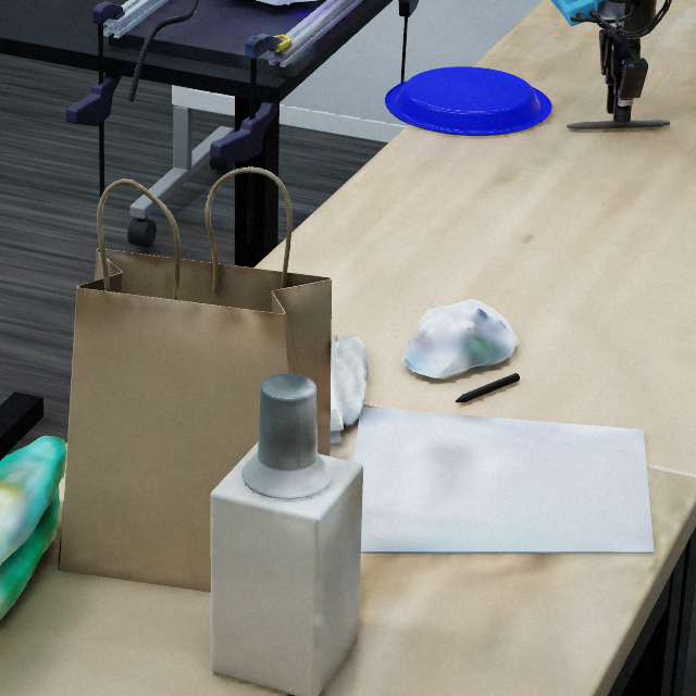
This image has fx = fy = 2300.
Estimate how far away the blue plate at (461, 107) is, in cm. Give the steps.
Real span: about 22.2 cm
Edges: (384, 101), (550, 101)
Span in pixels = 550 - 384 = 166 px
Depth = focal length * real span / span in pixels = 2300 * 22.2 / 166 = 307.6 cm
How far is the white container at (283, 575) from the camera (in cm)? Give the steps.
Real span: about 26.8 cm
Edges: (280, 691), (290, 374)
Span in pixels = sqrt((290 - 280)^2 + (691 - 374)^2) = 317 px
Depth = focal length * real span / span in pixels = 2300 * 26.8 / 317 = 194.4 cm
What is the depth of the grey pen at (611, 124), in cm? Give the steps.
Real span: about 13.8 cm
Edges: (566, 126), (669, 122)
Span in pixels = sqrt((669 - 566)^2 + (126 - 122)^2) = 103 px
Depth = focal length * real span / span in pixels = 2300 * 13.8 / 103 = 308.2 cm
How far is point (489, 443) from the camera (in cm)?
225.4
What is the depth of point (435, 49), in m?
4.77
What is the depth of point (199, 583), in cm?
201.1
